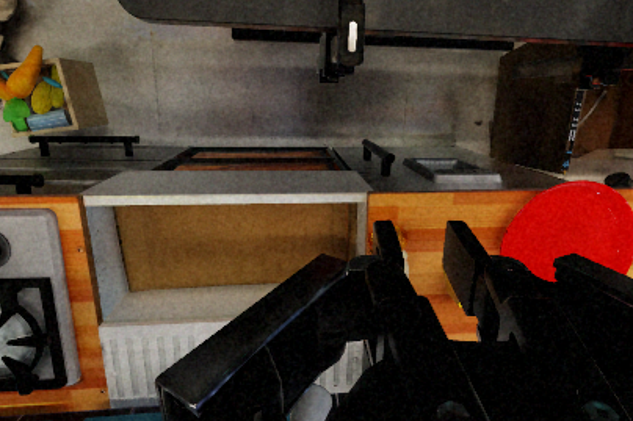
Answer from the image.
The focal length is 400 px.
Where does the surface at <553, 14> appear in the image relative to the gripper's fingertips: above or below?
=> Above
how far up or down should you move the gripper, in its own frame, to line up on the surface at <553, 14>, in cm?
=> Up 10.2 centimeters
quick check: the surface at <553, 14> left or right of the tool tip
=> Right
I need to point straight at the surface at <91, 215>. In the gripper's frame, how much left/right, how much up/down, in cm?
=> Left 32.2 centimeters, down 10.3 centimeters
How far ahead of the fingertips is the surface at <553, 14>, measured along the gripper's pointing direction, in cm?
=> ~19.3 centimeters
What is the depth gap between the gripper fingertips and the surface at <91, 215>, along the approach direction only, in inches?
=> ~10.9 inches
